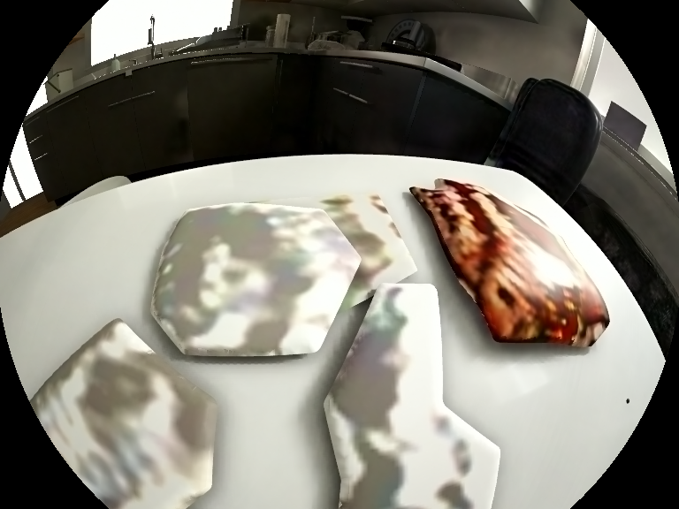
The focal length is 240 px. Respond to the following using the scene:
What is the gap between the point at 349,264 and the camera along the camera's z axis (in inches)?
4.09

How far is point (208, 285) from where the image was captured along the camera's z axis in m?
0.080

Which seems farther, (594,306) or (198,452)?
(594,306)

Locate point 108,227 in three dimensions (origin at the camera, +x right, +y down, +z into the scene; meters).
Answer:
(-0.147, -0.017, 0.099)

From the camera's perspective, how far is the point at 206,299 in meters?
0.077

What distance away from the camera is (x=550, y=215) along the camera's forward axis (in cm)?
23.9

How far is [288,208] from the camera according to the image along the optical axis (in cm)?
12.4

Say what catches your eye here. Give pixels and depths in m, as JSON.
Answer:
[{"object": "red white packet", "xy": [511, 298], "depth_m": 0.092}, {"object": "mottled white slab", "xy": [213, 306], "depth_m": 0.076}]

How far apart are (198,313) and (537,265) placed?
0.174 metres

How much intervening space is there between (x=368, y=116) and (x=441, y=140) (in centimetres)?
32.0

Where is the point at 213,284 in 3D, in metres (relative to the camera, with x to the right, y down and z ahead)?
(-0.048, 0.011, 0.081)

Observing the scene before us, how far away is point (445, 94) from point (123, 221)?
0.891 metres

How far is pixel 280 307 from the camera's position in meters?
0.081

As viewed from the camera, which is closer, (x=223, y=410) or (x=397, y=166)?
(x=223, y=410)

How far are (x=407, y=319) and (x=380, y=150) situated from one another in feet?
2.891

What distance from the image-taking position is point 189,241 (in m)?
0.094

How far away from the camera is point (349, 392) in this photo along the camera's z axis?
65 millimetres

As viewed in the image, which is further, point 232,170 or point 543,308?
point 232,170
